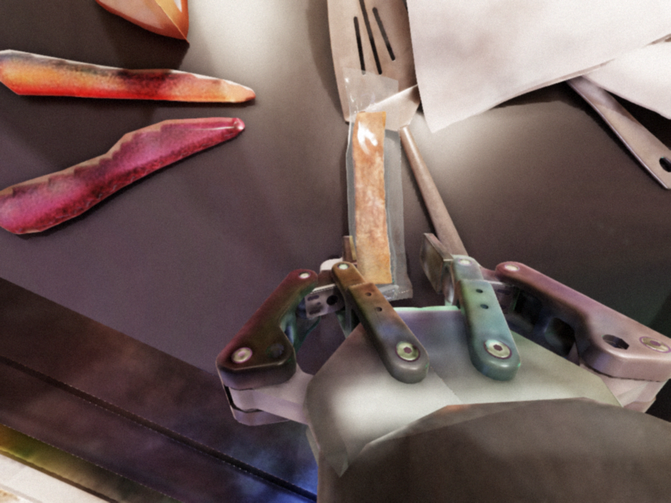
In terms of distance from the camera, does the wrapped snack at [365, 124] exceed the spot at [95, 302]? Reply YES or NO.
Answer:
NO
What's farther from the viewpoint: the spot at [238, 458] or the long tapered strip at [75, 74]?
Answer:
The spot at [238, 458]
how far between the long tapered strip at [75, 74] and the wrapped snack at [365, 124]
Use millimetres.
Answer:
Approximately 197 mm
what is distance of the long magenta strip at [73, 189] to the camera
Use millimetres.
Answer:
Approximately 179 mm
